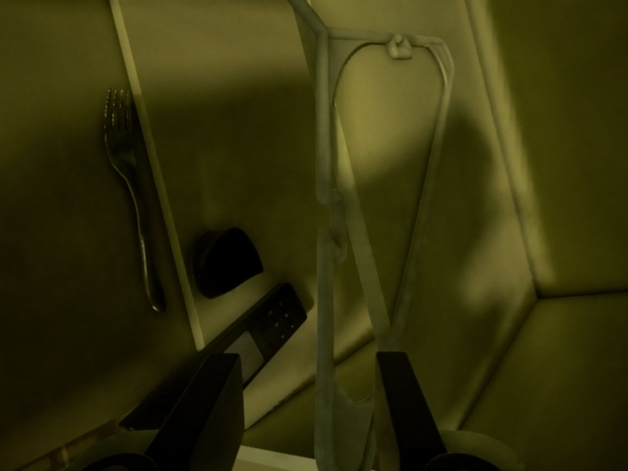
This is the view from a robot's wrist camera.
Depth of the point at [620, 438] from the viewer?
22.7cm
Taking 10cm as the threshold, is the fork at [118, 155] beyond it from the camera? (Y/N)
Y
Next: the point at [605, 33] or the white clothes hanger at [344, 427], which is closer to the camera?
the white clothes hanger at [344, 427]
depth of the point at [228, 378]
8.4cm
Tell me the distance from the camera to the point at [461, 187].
38.1cm
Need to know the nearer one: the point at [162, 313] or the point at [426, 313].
the point at [426, 313]
